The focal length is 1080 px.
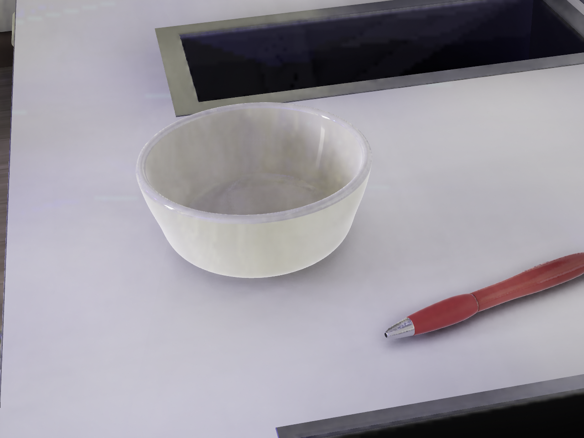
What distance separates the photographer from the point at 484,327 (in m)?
0.558

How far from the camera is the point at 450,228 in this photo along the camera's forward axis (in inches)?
25.06

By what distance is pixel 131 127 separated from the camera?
76.2 centimetres

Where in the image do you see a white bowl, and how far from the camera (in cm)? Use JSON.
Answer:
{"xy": [208, 201], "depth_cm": 64.5}

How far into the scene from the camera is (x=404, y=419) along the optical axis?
0.504 m

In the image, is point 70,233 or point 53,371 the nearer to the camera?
point 53,371

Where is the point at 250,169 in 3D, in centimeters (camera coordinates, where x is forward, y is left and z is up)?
(65.7, 2.5, 3.0)

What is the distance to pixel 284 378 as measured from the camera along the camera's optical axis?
532 millimetres

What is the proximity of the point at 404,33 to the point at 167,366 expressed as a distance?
48.4 centimetres

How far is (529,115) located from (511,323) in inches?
9.23

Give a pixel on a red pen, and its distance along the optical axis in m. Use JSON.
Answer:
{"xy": [464, 307], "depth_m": 0.555}

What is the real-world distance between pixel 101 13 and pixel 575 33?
40.2 centimetres

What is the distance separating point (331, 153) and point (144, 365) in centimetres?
17.2

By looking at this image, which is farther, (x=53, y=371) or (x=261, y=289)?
(x=261, y=289)

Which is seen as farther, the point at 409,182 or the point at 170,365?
the point at 409,182

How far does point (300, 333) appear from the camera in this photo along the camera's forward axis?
1.840 ft

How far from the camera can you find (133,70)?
2.761ft

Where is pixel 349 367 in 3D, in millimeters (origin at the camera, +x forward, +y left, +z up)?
(537, -28, -74)

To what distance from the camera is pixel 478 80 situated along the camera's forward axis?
800 mm
